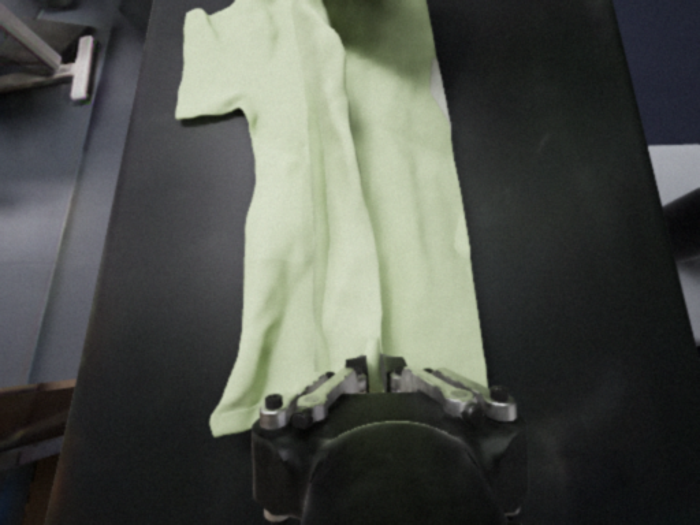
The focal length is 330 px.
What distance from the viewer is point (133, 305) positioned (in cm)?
35.6

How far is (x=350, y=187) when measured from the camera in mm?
251

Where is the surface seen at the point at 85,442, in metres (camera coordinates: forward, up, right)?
(0.326, -0.175, -0.258)

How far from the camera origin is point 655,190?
32.7 cm

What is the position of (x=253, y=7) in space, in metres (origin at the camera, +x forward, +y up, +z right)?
(0.425, 0.324, -0.123)

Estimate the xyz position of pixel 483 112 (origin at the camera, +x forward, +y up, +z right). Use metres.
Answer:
(0.369, 0.165, 0.147)

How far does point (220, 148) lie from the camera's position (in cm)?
39.4

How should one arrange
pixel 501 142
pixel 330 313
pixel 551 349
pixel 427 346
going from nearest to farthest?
pixel 330 313 → pixel 427 346 → pixel 551 349 → pixel 501 142

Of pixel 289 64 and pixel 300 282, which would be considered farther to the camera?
pixel 289 64

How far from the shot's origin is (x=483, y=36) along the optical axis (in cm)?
39.4

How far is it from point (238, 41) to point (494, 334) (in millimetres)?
458

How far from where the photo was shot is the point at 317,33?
0.27m

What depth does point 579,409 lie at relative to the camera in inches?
11.34

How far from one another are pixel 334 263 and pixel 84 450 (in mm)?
313

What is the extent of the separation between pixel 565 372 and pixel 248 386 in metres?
0.28

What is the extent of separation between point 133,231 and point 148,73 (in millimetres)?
220

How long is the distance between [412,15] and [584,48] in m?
0.20

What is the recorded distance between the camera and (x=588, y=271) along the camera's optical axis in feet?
1.03

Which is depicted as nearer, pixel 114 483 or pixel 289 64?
pixel 114 483

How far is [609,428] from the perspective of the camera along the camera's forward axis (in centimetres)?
28.2

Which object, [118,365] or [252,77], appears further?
[252,77]

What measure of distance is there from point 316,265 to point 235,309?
13.2cm

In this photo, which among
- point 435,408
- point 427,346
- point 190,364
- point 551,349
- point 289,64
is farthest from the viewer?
point 289,64
